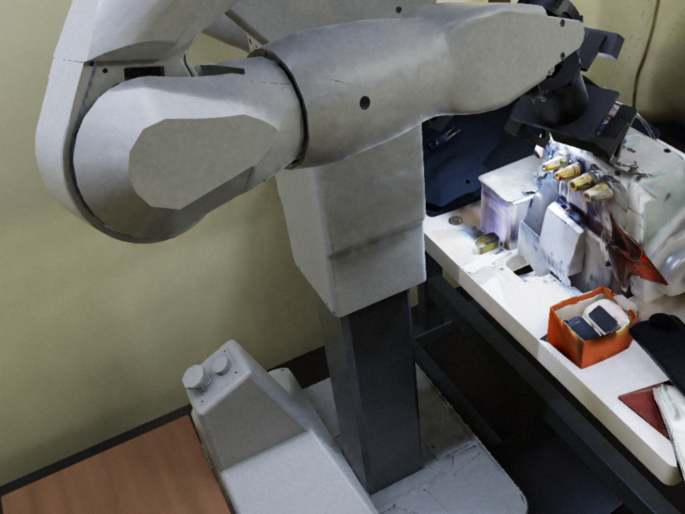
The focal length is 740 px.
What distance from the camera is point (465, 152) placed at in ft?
4.293

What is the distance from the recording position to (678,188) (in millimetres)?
958

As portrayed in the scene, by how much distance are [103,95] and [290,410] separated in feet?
2.718

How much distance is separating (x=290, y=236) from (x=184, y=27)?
699 millimetres

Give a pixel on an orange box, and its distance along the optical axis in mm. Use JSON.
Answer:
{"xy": [623, 339], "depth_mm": 953}

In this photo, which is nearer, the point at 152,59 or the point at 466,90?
the point at 152,59

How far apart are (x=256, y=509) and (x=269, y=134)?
2.779 ft

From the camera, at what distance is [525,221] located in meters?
1.105

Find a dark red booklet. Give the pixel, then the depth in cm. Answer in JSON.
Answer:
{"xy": [638, 403], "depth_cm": 89.4}

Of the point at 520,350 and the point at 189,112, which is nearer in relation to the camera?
the point at 189,112

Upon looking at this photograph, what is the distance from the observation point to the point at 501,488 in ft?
4.548

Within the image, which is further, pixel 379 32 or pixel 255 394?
pixel 255 394

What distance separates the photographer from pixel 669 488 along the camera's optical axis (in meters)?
1.613

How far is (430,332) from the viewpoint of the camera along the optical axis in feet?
6.570

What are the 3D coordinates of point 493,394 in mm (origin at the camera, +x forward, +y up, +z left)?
(1869, -347, -381)

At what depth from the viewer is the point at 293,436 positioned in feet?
4.070

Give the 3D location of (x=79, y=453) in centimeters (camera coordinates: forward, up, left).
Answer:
(187.2, -49.4, 66.2)

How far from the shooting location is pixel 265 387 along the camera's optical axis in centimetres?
115.1

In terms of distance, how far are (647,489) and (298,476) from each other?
650 millimetres
